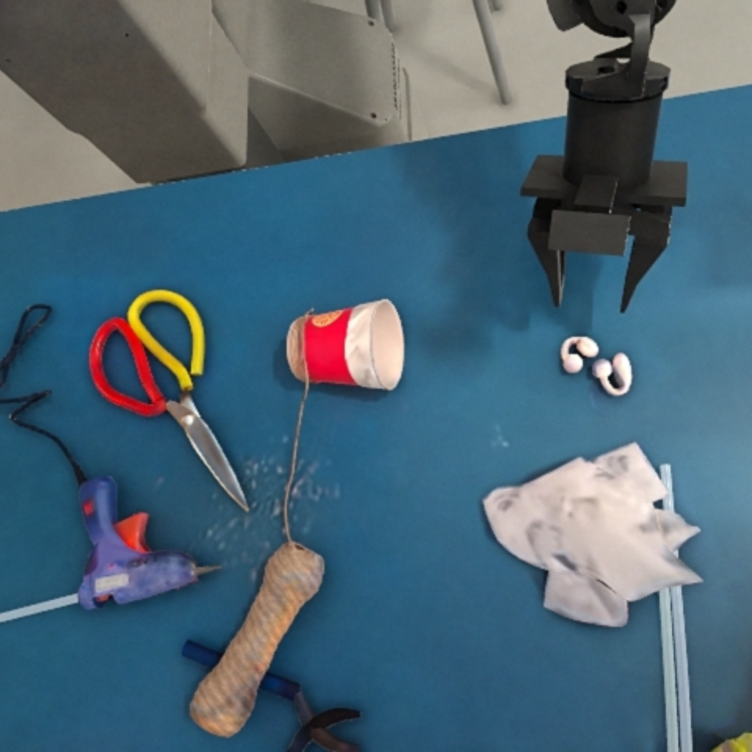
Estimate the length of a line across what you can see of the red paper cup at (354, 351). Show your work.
Actual size ≈ 6.3 cm
Endpoints: (354, 307), (354, 385)
Size in the image = 385 − 307 = 78 px
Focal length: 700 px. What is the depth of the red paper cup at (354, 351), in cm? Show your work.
Depth = focal length × actual size / size in the image = 700 × 6.3 / 78 = 56.5 cm
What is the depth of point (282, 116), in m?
1.129
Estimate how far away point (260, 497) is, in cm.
60.1
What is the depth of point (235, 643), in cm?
53.1
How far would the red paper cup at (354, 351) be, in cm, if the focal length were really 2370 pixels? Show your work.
Depth = focal length × actual size / size in the image = 2370 × 6.3 / 78 = 191.4 cm
